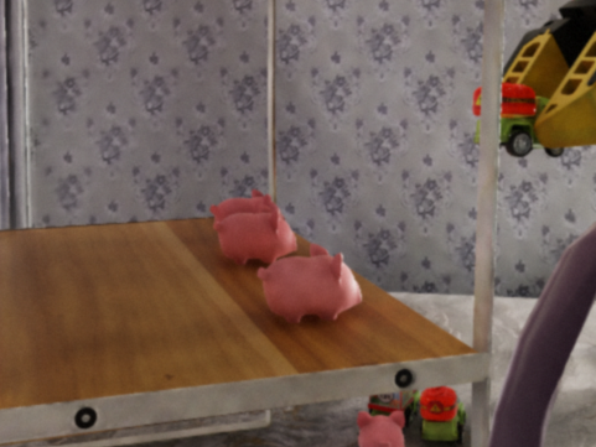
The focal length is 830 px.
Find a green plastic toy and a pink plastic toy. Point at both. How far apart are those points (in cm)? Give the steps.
Green plastic toy: at (438, 415), depth ≈ 59.1 cm
Pink plastic toy: at (284, 287), depth ≈ 37.5 cm
Gap across the image ≈ 17.9 cm
Depth gap = 59.1 - 37.5 = 21.6 cm
Total distance = √(gap across the image² + depth gap²) = √(17.9² + 21.6²) = 28.1 cm
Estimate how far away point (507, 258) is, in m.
1.038
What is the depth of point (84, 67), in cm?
107.9
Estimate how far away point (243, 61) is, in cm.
105.6
